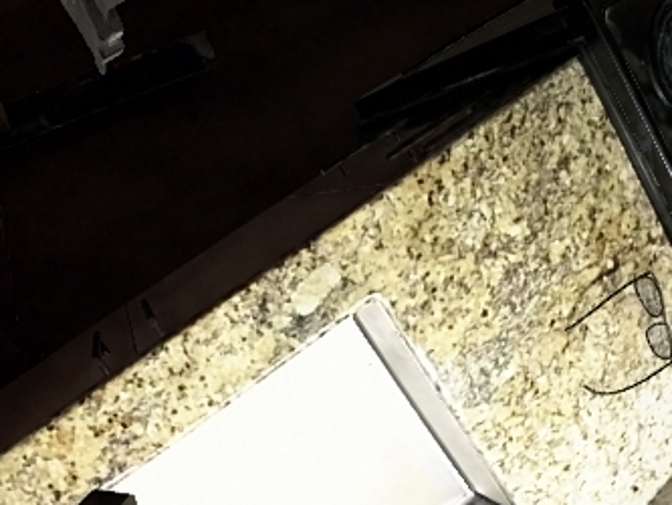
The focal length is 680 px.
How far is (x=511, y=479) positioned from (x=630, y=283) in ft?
0.96

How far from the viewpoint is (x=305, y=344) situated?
2.320ft

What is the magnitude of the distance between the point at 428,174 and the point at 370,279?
5.29 inches

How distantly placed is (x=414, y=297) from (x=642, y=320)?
13.87 inches

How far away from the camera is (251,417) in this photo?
0.85 m

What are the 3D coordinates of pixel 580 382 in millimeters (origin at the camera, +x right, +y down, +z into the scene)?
(309, 174, 828)

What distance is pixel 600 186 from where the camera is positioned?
83.0 centimetres

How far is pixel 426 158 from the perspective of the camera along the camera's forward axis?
746 mm

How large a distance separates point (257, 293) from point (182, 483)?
31.0cm

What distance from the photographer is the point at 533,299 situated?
799mm

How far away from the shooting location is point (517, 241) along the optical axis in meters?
0.79

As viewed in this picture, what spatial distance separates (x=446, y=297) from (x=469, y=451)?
21.9cm

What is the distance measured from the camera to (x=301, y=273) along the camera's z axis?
0.70 metres

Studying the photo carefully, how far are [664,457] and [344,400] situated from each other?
1.561ft

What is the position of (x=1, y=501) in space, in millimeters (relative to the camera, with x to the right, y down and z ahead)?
(-341, 257, 606)

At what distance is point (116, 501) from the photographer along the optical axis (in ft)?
0.33

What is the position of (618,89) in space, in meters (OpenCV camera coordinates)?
(0.354, -0.201, 0.784)

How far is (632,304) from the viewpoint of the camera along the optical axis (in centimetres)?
85.5
